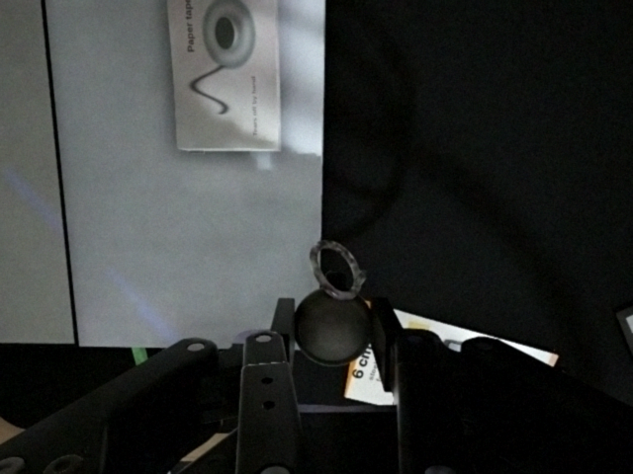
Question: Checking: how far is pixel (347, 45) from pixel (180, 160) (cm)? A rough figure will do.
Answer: 11

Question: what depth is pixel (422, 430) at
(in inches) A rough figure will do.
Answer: 3

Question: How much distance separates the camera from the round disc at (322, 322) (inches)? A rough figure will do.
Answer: 6

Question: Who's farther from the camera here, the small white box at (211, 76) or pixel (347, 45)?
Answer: pixel (347, 45)

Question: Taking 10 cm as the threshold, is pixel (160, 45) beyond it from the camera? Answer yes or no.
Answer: Yes.

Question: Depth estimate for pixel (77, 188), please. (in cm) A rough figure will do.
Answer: 19

